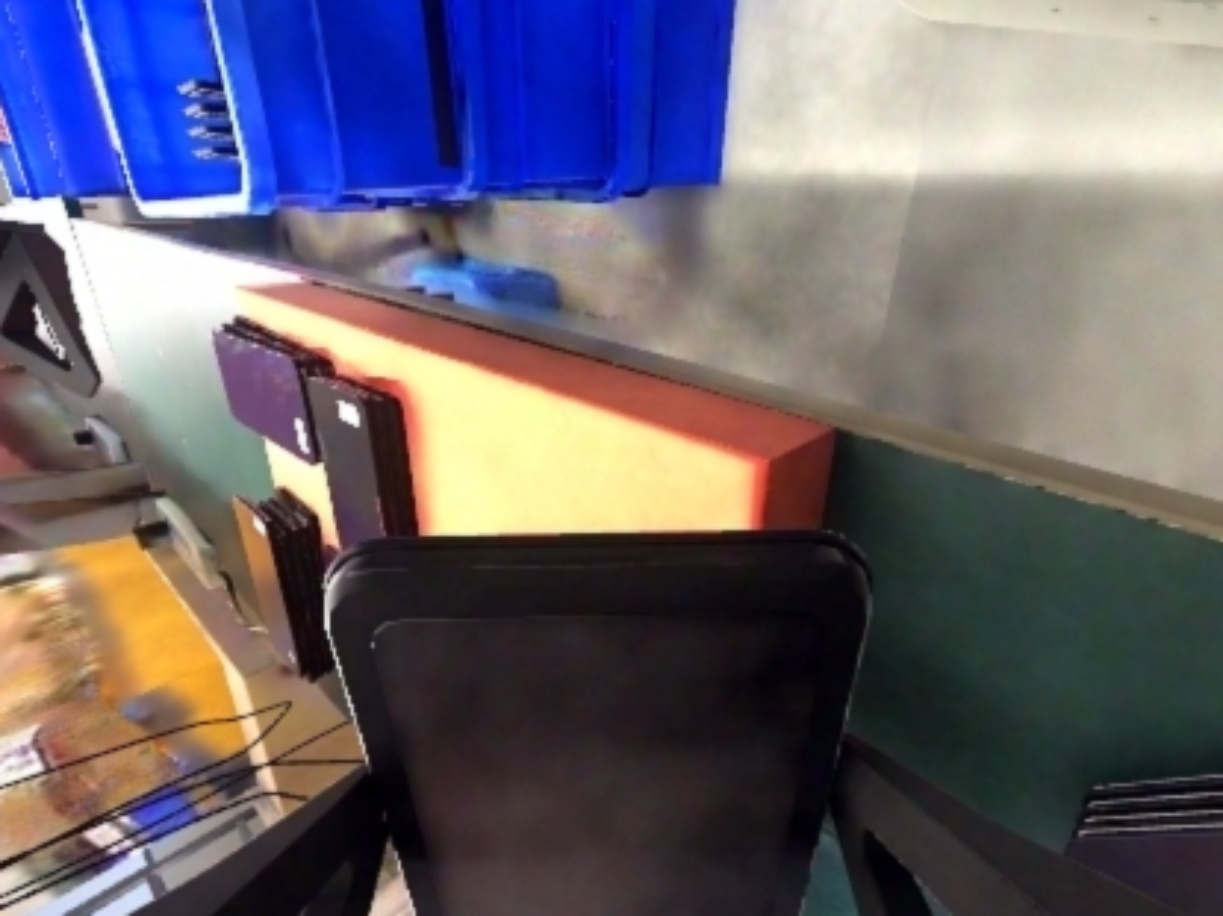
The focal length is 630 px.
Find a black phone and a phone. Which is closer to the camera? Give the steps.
Black phone: at (1150, 790), depth ≈ 20.5 cm
Phone: at (587, 888), depth ≈ 11.1 cm
Depths: 11.1 < 20.5
Closer: phone
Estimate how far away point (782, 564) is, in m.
0.080
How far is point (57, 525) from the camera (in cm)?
118.8
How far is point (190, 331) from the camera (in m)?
0.832
